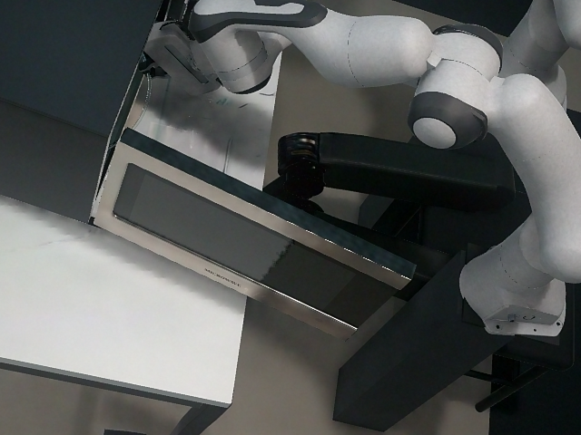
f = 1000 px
Query: What's the additional depth of the spot at column 569, row 331 compared with the spot at column 37, row 67?
Result: 82 centimetres
Query: What's the additional depth of the spot at column 120, row 273 compared with the spot at column 403, row 42?
Result: 26 centimetres
Query: What's the additional depth of the spot at column 450, row 316 compared with the spot at column 150, row 163?
Result: 42 centimetres
Query: Quick one: depth of the spot at column 221, row 200?
Result: 153 centimetres
Query: how far the spot at column 403, row 42 from the spot at column 150, row 163
Result: 42 centimetres
